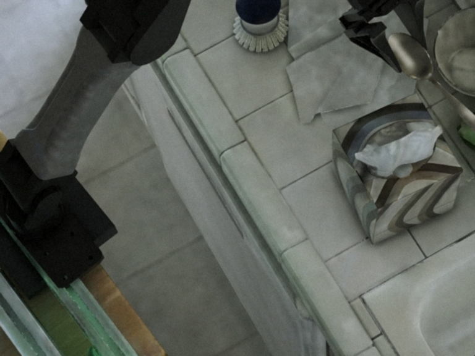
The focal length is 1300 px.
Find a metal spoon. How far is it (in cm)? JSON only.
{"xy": [419, 70], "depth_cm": 160.5}
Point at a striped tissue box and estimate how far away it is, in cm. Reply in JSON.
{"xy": [422, 191], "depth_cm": 150.3}
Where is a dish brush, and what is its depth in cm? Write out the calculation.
Location: (256, 20)
Edge pixels: (233, 25), (286, 25)
Apparent size = 286 - 233 = 53 px
Actual size: about 7.0 cm
Depth = focal length * actual size / apparent size = 1300 * 7.0 / 53 = 171.7 cm
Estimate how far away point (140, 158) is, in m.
2.672
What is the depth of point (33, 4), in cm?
282.3
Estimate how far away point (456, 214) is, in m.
1.618
